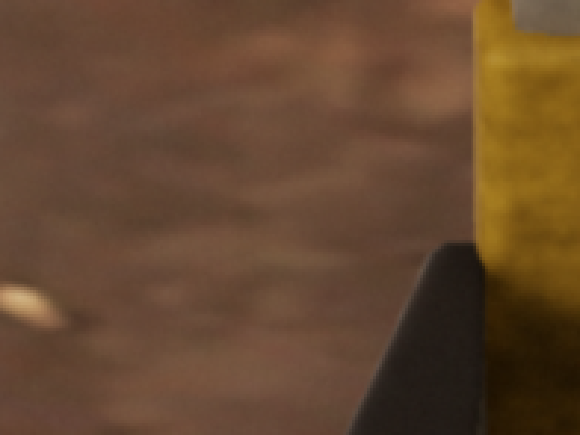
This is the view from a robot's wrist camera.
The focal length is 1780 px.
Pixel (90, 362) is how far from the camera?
40.2cm
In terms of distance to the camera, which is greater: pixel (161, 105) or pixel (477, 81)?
Pixel (161, 105)
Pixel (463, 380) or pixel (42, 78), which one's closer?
Pixel (463, 380)
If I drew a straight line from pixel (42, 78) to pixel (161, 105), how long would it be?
2.2cm
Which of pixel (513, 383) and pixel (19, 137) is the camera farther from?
Pixel (19, 137)
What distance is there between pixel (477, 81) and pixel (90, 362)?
31.1cm
